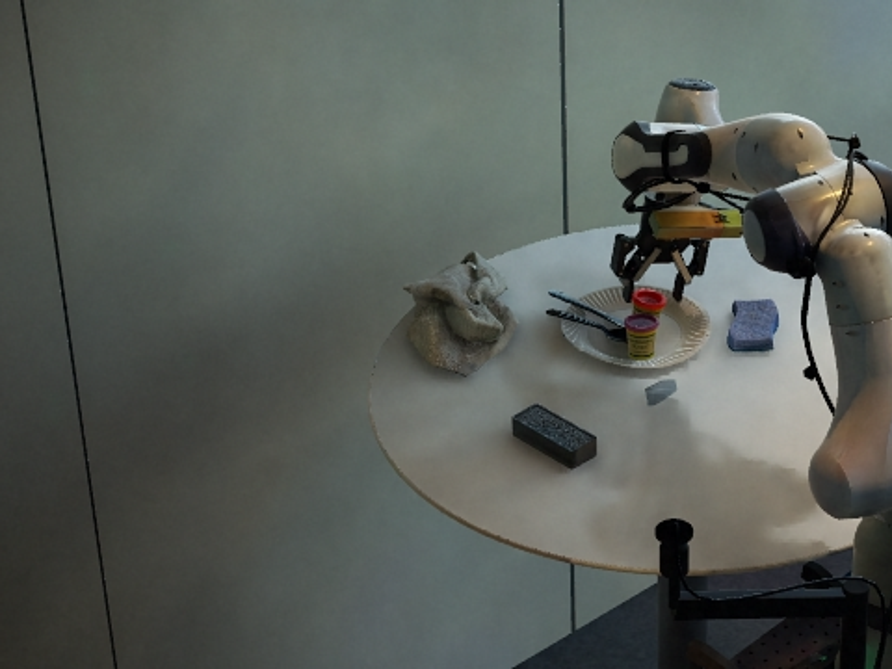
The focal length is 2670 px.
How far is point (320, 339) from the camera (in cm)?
432.1
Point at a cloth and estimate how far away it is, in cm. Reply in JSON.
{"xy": [478, 326], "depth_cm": 394.0}
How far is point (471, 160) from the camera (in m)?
4.398
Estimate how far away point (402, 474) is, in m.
3.696
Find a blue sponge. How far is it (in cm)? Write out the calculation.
Location: (760, 329)
Edges: (732, 325), (778, 325)
Apparent size = 778 - 732 = 46 px
True size ~ 7.0 cm
Depth = focal length * true size / apparent size = 2670 * 7.0 / 46 = 406.3 cm
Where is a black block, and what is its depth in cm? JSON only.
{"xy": [537, 424], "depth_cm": 374.1}
